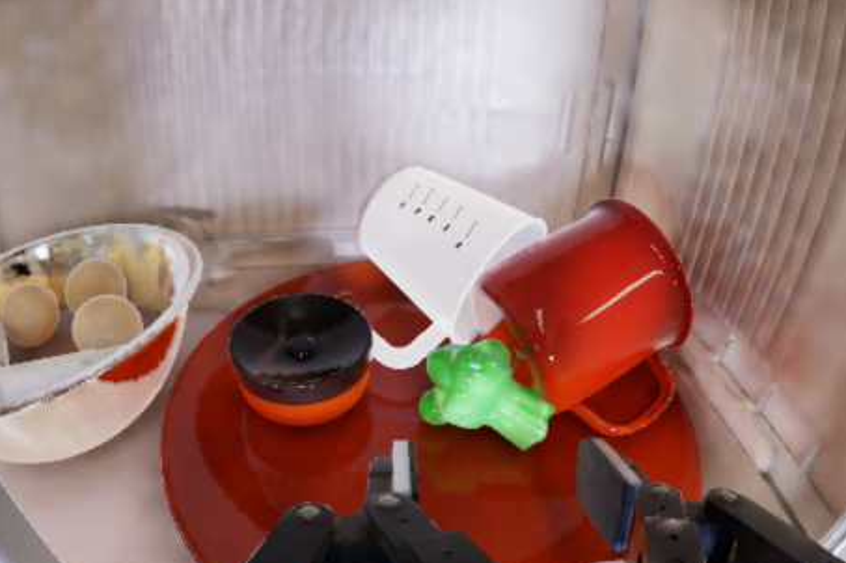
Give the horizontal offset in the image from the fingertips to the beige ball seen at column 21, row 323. Estimate: 25.0 cm to the left.
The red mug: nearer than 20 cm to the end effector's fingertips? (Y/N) Y
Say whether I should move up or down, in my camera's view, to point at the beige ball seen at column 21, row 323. Shift up, then it points at the beige ball seen at column 21, row 323.
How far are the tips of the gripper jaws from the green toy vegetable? Estimated at 5.1 cm.
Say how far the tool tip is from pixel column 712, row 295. Estimated at 15.6 cm.
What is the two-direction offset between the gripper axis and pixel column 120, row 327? Roughly 17.4 cm to the left and 3.5 cm up.
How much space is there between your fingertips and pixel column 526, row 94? 23.0 cm in a straight line.
